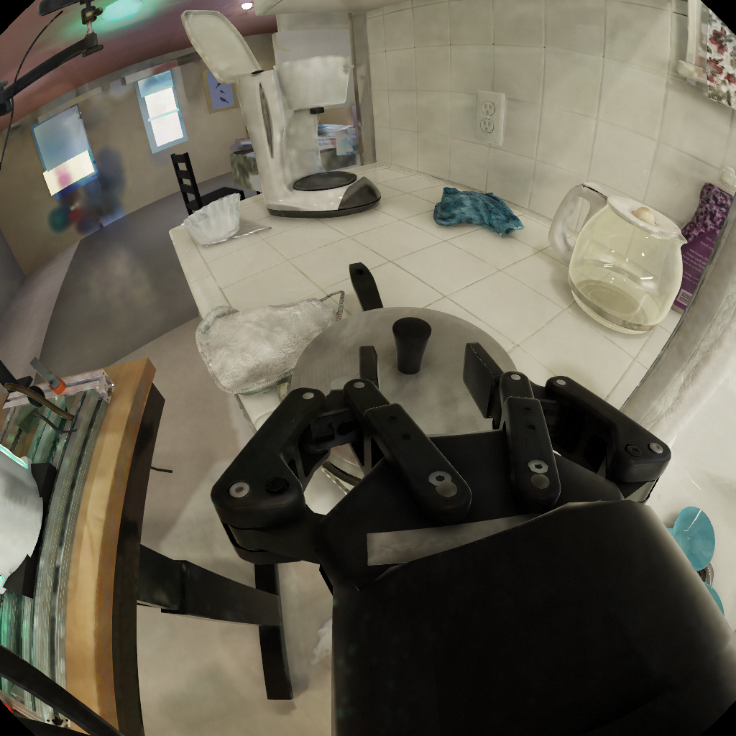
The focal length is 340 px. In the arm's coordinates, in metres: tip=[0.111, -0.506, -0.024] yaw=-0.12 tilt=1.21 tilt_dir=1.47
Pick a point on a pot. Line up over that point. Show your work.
Pot: pixel (371, 291)
Spot straight below the gripper: (415, 402)
Error right in the image ≈ -0.020 m
Error up in the image ≈ 0.156 m
Image right, in the arm's axes = (cos(yaw), sin(yaw)) = (cos(-0.12), sin(-0.12)) = (0.993, -0.120)
Image up, in the arm's axes = (-sin(yaw), cos(yaw)) = (0.120, 0.993)
Move = error right × image right + error up × image up = -0.020 × (0.993, -0.120) + 0.156 × (0.120, 0.993) = (-0.001, 0.157) m
Goal = tip + move = (0.111, -0.506) + (-0.001, 0.157) = (0.110, -0.349) m
Distance to move = √((-0.001)² + 0.157²) = 0.157 m
Lined up before the move (within 0.02 m)? 0.157 ≥ 0.02, so no
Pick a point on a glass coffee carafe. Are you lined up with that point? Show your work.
Glass coffee carafe: pixel (622, 277)
Spot straight below the gripper: (415, 402)
Error right in the image ≈ 0.253 m
Error up in the image ≈ 0.137 m
Image right, in the arm's axes = (cos(yaw), sin(yaw)) = (cos(-0.12), sin(-0.12)) = (0.993, -0.120)
Image up, in the arm's axes = (-sin(yaw), cos(yaw)) = (0.120, 0.993)
Move = error right × image right + error up × image up = 0.253 × (0.993, -0.120) + 0.137 × (0.120, 0.993) = (0.268, 0.106) m
Goal = tip + move = (0.111, -0.506) + (0.268, 0.106) = (0.379, -0.400) m
Distance to move = √(0.268² + 0.106²) = 0.288 m
Lined up (within 0.02 m)? 0.288 ≥ 0.02, so no
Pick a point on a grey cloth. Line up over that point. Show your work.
Grey cloth: pixel (250, 335)
Spot straight below the gripper: (415, 402)
Error right in the image ≈ -0.148 m
Error up in the image ≈ 0.145 m
Image right, in the arm's axes = (cos(yaw), sin(yaw)) = (cos(-0.12), sin(-0.12)) = (0.993, -0.120)
Image up, in the arm's axes = (-sin(yaw), cos(yaw)) = (0.120, 0.993)
Move = error right × image right + error up × image up = -0.148 × (0.993, -0.120) + 0.145 × (0.120, 0.993) = (-0.130, 0.162) m
Goal = tip + move = (0.111, -0.506) + (-0.130, 0.162) = (-0.019, -0.344) m
Distance to move = √((-0.130)² + 0.162²) = 0.208 m
Lined up before the move (within 0.02 m)? 0.208 ≥ 0.02, so no
